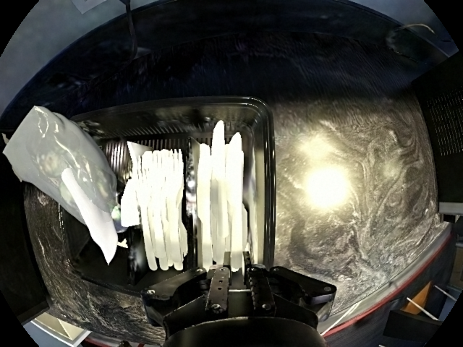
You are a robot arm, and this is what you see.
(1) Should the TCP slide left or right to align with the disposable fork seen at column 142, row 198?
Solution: That's left.
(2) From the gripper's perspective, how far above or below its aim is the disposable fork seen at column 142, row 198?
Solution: Roughly 61 mm up.
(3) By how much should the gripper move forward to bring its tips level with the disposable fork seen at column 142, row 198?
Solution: Estimated 28 mm.
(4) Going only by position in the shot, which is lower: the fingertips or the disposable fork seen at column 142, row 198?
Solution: The fingertips are lower in the shot.
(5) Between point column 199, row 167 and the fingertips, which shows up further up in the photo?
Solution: Point column 199, row 167 is further up in the photo.
